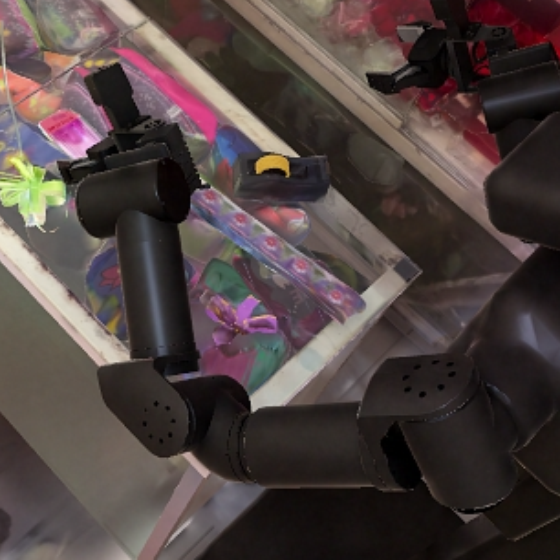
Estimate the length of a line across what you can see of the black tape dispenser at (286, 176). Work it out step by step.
Actual size: about 14.6 cm
Edge pixels: (232, 174), (329, 179)
Size in pixels = sqrt((329 - 232)^2 + (179 - 174)^2) = 97 px
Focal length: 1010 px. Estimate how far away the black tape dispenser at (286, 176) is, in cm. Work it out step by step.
Depth = focal length * actual size / size in pixels = 1010 * 14.6 / 97 = 152.0 cm
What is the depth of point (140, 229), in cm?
113.5
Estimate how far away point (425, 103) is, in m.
2.001
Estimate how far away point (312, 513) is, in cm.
203.1
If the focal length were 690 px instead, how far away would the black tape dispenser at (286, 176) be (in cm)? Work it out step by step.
Depth = focal length * actual size / size in pixels = 690 * 14.6 / 97 = 103.9 cm
